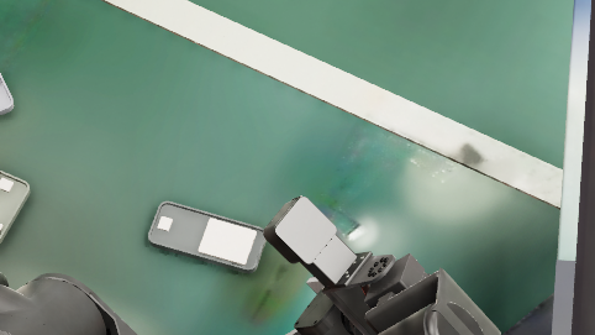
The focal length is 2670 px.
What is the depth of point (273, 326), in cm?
266.3
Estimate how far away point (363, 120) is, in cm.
277.8
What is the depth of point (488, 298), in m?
2.691
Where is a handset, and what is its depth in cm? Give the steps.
Location: (193, 240)
Edge pixels: (153, 221), (261, 252)
Span in pixels = sqrt((261 - 153)**2 + (252 - 221)**2) = 112 px
Physical span ~ 11.4 cm
Distance from the camera = focal length * physical span / span in pixels = 2670 * 11.4 / 112 = 271.8 cm
